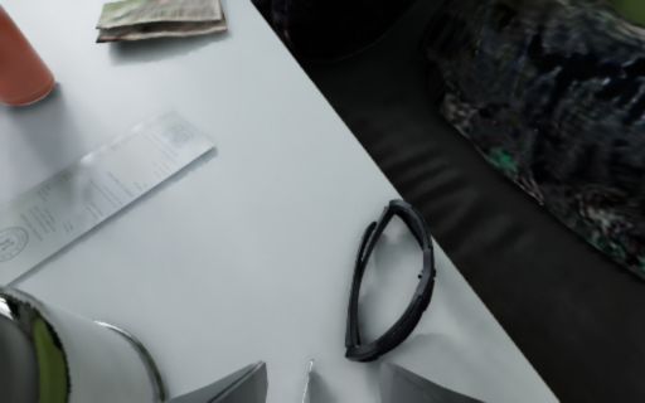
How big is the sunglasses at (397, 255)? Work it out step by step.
Physical span ≈ 12.3 cm
Edge pixels: (381, 356), (406, 201)
Apparent span = √((406 - 381)² + (356 - 201)²) = 157 px
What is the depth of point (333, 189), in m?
0.335
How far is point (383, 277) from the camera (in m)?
0.287
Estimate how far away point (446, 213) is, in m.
0.570
